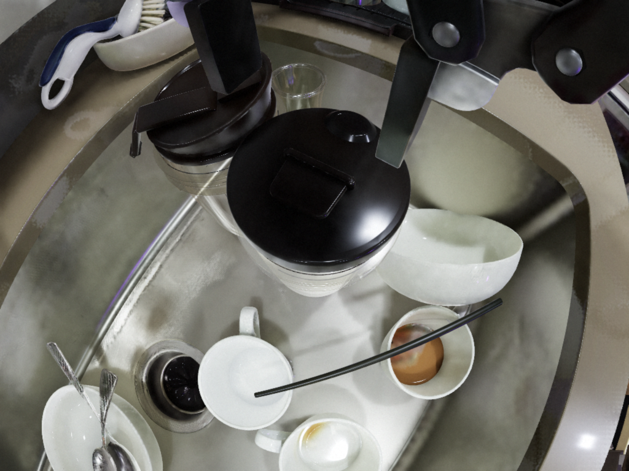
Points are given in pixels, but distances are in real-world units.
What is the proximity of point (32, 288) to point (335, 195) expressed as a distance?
0.946 ft

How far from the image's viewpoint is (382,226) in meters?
0.128

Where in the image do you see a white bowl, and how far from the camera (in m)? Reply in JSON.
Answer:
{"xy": [477, 252], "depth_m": 0.299}

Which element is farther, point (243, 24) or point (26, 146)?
point (26, 146)

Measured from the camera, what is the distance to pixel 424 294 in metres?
0.217

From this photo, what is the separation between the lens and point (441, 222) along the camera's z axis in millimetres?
334

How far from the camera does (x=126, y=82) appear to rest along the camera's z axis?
0.196m

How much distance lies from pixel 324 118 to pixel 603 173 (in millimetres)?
310

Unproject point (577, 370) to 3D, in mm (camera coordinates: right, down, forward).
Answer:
(171, 88, 110)

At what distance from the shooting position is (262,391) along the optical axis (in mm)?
209

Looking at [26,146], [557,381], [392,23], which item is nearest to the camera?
[557,381]

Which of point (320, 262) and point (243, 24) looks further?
point (320, 262)

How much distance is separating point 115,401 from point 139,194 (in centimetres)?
22.6

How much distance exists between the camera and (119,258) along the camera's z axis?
27.4cm

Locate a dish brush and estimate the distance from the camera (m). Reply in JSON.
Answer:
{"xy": [62, 52], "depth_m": 0.138}

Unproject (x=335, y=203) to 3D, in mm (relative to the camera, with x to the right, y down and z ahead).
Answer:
(9, -14, 128)

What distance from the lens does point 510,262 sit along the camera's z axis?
0.194 meters

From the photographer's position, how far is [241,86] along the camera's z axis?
157 millimetres

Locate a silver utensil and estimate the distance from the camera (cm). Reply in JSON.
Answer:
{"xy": [104, 386], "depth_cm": 19.4}

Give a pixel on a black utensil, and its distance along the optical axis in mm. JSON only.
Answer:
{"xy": [405, 349], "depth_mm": 220}

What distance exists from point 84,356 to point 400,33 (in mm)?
531

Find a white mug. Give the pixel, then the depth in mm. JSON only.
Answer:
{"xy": [231, 378], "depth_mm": 222}
